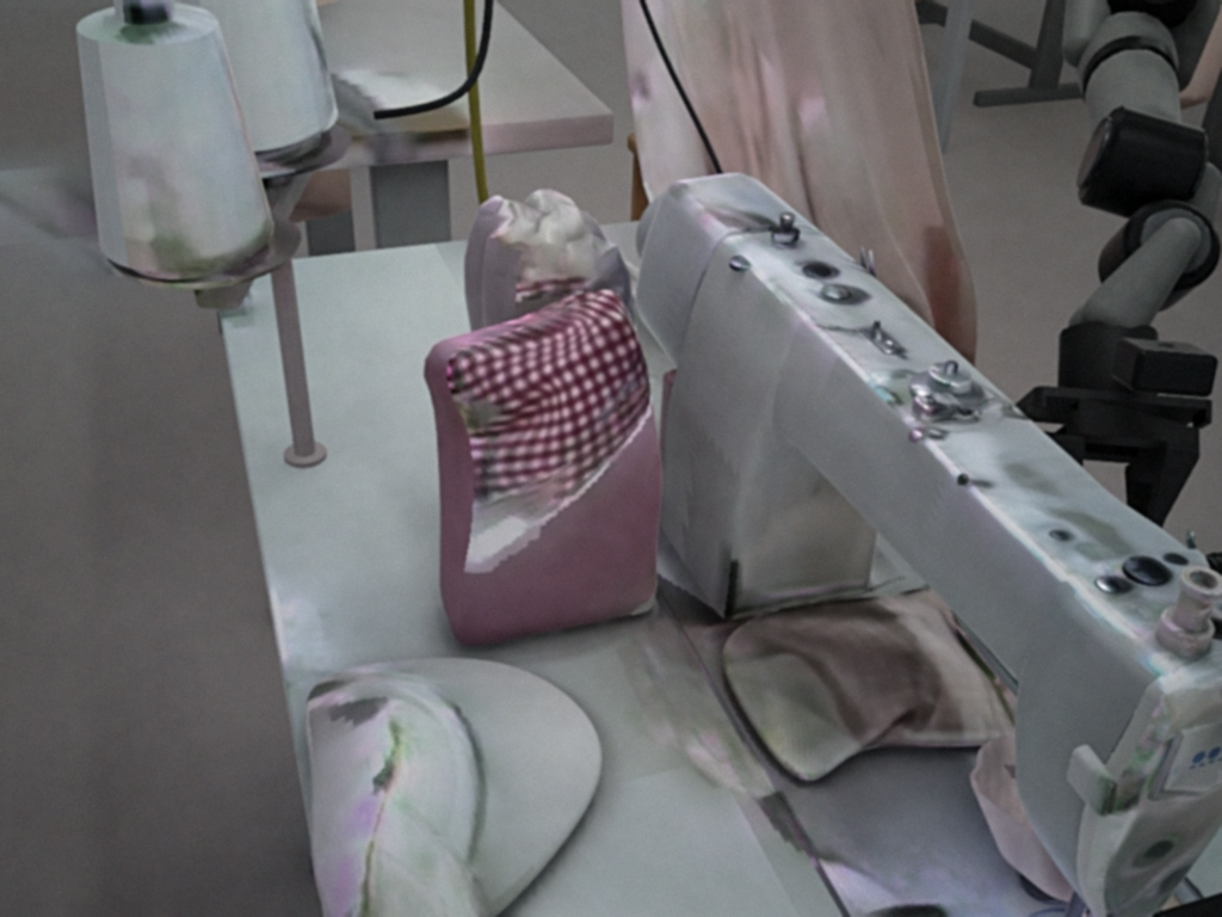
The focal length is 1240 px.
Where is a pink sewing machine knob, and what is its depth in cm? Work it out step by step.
Position in the image: (1193, 635)
Edge pixels: (1175, 653), (1209, 569)
Size in the image = √((1209 - 1175)² + (653 - 569)²) = 91 px
Physical size ≈ 3.3 cm
Depth = focal length × physical size / size in the image = 1240 × 3.3 / 91 = 45.0 cm
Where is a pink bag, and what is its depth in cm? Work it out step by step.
Position in the image: (582, 530)
Edge pixels: (439, 483), (659, 450)
Size in the image = √((659 - 439)² + (483 - 450)²) = 222 px
Physical size ≈ 13.2 cm
Depth = focal length × physical size / size in the image = 1240 × 13.2 / 222 = 73.7 cm
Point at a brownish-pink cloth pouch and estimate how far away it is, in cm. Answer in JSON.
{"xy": [893, 647], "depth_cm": 73.7}
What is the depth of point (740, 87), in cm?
117.6
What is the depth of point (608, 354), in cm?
68.9
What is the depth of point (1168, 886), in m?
0.527
